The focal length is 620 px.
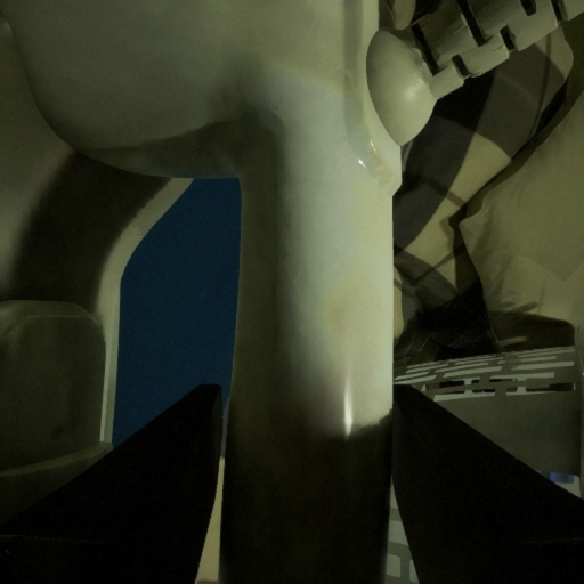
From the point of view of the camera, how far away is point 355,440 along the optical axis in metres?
0.094

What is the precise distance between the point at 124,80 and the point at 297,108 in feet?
0.091

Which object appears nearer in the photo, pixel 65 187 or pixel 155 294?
pixel 65 187

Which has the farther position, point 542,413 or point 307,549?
point 542,413

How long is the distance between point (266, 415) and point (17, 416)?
5.4 cm

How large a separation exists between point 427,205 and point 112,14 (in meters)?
0.599

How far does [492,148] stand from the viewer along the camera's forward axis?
682 millimetres

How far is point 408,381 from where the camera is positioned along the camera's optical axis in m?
0.872

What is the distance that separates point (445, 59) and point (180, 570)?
3.43 inches

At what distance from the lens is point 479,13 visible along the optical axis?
9.2cm

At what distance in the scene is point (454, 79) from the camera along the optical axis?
0.321ft

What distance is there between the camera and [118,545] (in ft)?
0.219

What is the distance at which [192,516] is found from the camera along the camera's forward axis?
3.77 inches

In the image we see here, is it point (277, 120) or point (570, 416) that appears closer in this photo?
point (277, 120)

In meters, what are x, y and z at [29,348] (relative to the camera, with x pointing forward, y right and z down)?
(0.119, -0.051, 0.011)

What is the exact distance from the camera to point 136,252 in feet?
0.800

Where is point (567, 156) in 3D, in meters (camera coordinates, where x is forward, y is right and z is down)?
(0.718, 0.321, -0.158)

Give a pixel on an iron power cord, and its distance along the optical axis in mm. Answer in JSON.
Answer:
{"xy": [479, 32], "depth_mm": 96}
